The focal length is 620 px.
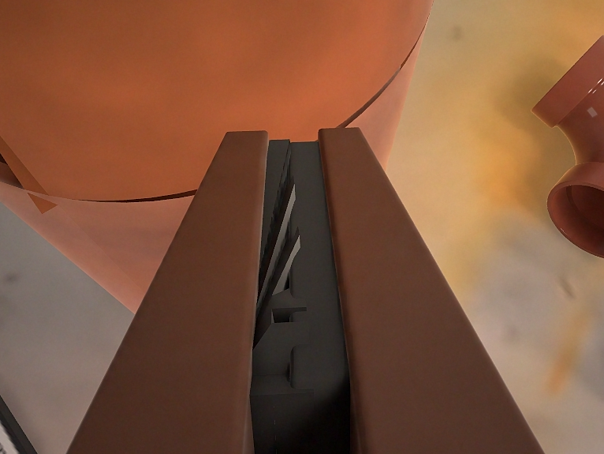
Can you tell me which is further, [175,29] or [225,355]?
[175,29]

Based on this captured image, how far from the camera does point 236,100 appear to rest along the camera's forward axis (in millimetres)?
83

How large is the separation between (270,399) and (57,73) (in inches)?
2.18

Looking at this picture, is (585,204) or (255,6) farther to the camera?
(585,204)

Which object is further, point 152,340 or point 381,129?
point 381,129

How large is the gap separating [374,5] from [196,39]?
2.8 centimetres

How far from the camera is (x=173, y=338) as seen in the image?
0.03m

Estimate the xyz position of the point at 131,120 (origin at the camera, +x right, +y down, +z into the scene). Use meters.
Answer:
(-0.022, -0.014, 0.081)

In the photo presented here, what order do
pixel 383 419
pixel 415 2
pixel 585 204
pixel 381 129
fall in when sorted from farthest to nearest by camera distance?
pixel 585 204 → pixel 381 129 → pixel 415 2 → pixel 383 419

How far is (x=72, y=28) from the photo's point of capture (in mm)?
66

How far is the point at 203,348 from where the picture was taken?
0.03m

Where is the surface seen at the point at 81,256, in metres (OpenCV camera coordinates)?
(-0.049, 0.006, 0.137)

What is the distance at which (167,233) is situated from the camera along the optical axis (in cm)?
11.2

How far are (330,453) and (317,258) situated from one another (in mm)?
13

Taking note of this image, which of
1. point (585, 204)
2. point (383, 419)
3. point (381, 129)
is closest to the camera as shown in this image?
point (383, 419)

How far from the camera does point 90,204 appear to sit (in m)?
0.10

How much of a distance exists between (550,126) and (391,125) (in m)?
0.34

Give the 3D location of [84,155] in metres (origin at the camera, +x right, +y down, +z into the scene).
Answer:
(-0.030, -0.010, 0.087)

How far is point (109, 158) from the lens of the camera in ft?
0.29

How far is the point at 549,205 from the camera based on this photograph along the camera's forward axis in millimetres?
415

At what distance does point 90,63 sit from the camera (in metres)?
0.07
